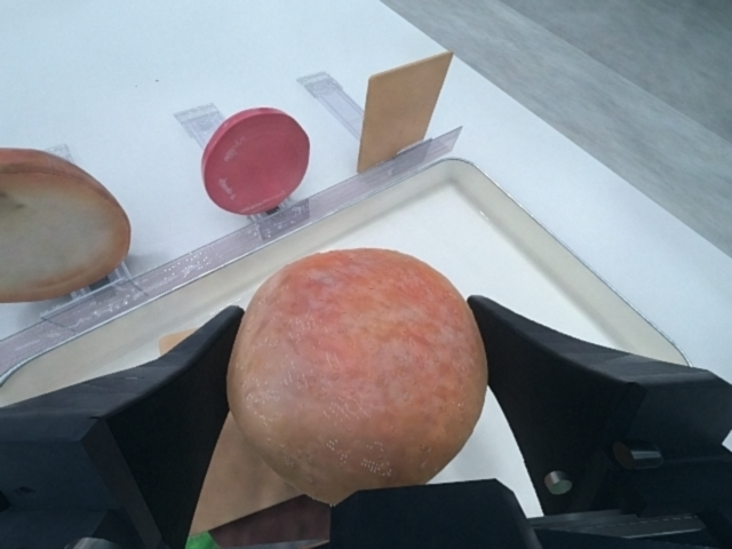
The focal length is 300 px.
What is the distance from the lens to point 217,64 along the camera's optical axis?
33.6cm

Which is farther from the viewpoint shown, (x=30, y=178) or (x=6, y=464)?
(x=30, y=178)

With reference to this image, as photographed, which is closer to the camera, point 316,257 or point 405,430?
point 405,430

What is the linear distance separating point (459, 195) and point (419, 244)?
7.7 centimetres

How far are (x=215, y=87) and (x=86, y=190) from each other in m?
0.23

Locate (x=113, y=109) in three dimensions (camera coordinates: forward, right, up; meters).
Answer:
(0.282, -0.241, 0.158)

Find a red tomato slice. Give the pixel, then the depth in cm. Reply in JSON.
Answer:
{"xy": [264, 169], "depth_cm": 20.6}

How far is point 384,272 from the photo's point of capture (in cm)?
10.8

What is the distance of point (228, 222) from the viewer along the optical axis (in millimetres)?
241

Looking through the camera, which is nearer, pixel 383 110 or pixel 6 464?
pixel 6 464

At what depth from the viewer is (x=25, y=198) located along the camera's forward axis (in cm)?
13.9

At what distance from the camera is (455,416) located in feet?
0.29

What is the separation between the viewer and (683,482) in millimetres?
57

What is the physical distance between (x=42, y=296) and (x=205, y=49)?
322 millimetres

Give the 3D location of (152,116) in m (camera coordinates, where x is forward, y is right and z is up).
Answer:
(0.285, -0.205, 0.153)

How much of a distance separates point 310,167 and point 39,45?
323 mm

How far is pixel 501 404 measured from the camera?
4.00 inches

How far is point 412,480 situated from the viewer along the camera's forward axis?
8.4 centimetres

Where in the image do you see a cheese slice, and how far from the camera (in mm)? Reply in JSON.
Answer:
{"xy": [396, 104], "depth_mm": 239}
